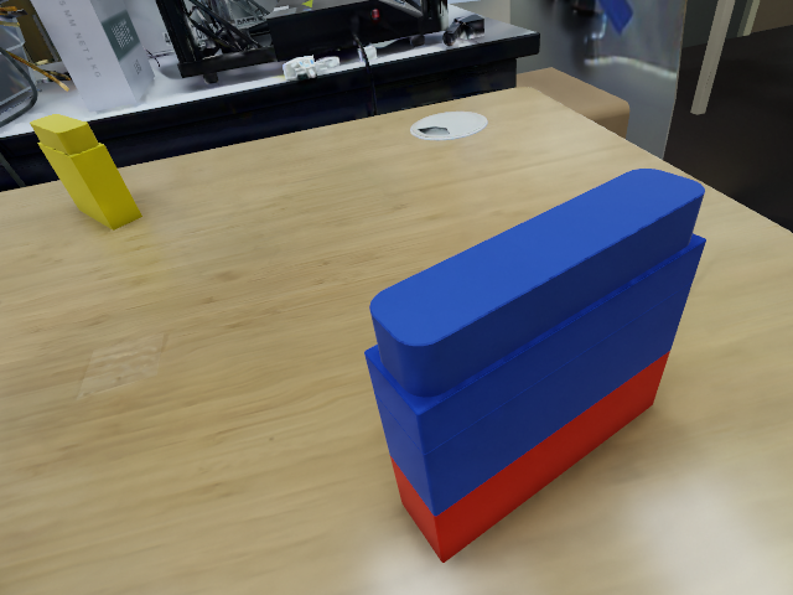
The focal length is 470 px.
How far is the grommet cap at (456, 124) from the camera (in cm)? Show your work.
Real size ≈ 8.9 cm
Opposite edges: (413, 124), (484, 124)
Apparent size = 484 − 413 = 71 px
Depth = focal length × real size ÷ apparent size = 470 × 8.9 ÷ 71 = 58.9 cm
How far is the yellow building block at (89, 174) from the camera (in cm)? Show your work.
Real size ≈ 12.8 cm
Opposite edges: (52, 114), (121, 226)
Apparent size = √((121 − 52)² + (226 − 114)²) = 132 px
Depth = focal length × real size ÷ apparent size = 470 × 12.8 ÷ 132 = 45.6 cm
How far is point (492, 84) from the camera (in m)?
0.779
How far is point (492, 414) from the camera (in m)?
0.147
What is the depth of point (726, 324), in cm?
26.1
